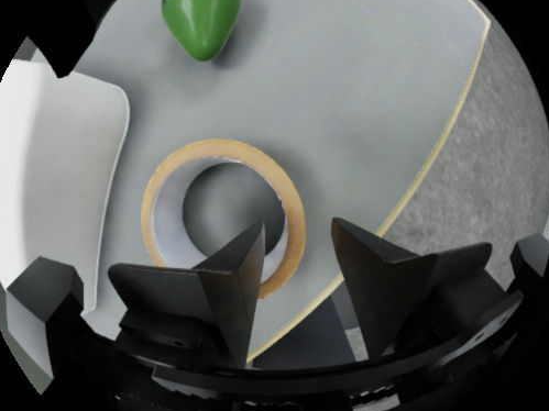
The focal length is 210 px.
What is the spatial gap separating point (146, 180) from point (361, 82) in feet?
0.60

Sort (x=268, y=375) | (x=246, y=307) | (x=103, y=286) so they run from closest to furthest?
(x=268, y=375)
(x=246, y=307)
(x=103, y=286)

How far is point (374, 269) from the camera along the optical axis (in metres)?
0.06

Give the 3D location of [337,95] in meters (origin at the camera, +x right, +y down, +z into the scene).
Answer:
(0.045, -0.080, 0.129)

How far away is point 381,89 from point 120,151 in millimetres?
216

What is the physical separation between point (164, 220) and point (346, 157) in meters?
0.13

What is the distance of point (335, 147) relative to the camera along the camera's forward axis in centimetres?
13.5

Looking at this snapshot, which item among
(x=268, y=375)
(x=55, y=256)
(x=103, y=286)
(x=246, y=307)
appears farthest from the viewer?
(x=103, y=286)

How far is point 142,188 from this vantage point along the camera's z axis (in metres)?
0.14

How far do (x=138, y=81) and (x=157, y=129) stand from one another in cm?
5.5

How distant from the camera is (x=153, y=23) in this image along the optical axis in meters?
0.12

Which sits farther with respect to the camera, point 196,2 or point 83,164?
point 83,164

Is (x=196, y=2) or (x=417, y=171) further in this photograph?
(x=417, y=171)

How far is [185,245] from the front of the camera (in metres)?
0.14

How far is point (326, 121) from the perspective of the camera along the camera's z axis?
0.13 m

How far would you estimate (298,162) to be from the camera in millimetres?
137

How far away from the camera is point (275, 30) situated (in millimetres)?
121

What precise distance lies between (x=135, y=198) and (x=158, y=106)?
0.253 feet

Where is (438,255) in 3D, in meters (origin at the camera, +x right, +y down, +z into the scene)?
(0.037, 0.011, 0.035)

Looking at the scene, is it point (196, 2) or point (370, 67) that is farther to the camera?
point (370, 67)

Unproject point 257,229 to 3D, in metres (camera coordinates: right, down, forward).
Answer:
(-0.008, 0.011, 0.095)

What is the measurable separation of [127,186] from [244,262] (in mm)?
140

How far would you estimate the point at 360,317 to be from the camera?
73mm
